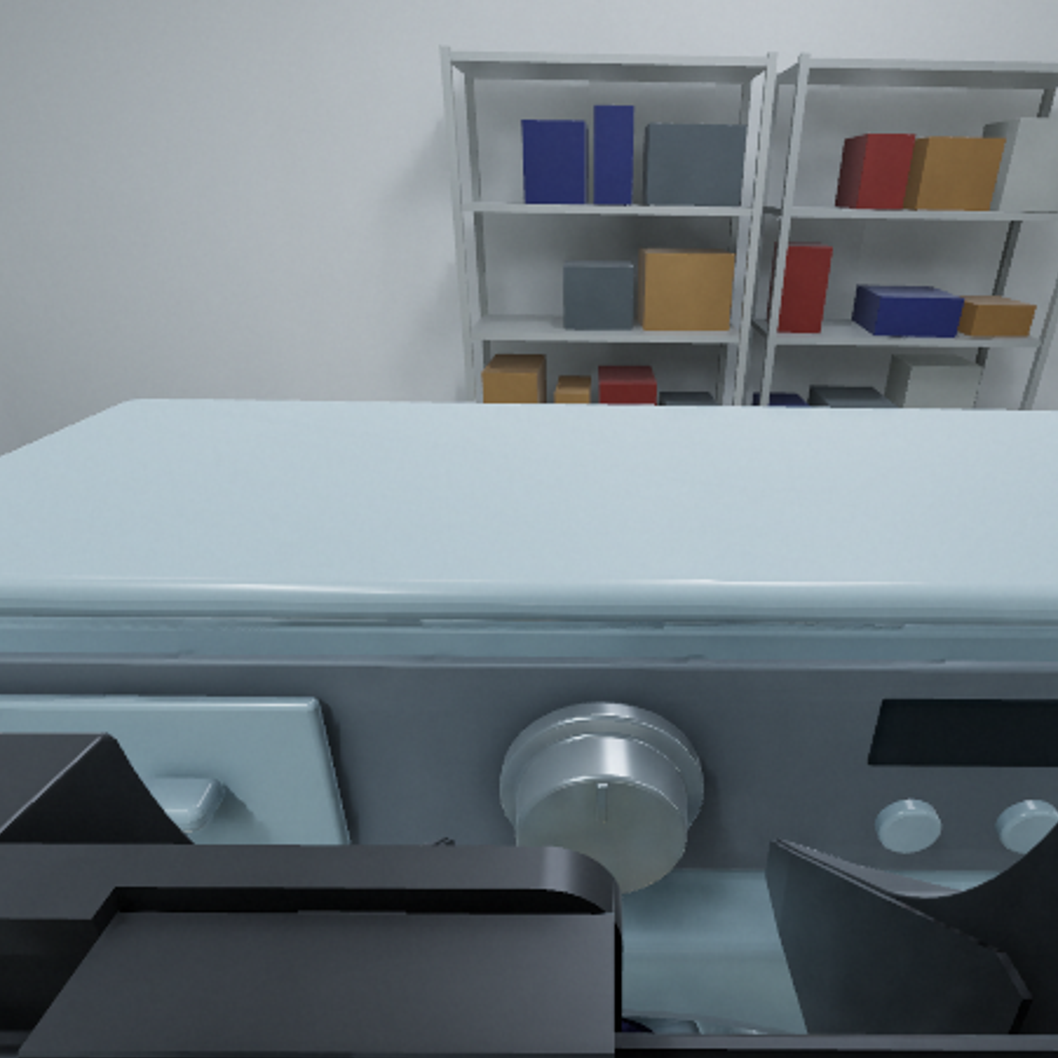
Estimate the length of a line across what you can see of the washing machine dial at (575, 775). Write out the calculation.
Physical size ≈ 4.4 cm
Opposite edges: (510, 746), (689, 825)
Size in pixels = sqrt((689 - 510)^2 + (825 - 746)^2) = 196 px
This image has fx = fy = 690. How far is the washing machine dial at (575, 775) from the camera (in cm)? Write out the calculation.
Distance from the camera = focal length * physical size / size in pixels = 690 * 4.4 / 196 = 15.5 cm
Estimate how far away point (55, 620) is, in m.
0.154
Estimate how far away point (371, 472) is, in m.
0.204
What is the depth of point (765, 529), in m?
0.174
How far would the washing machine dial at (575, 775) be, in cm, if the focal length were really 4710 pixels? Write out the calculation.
Distance from the camera = focal length * physical size / size in pixels = 4710 * 4.4 / 196 = 105.7 cm
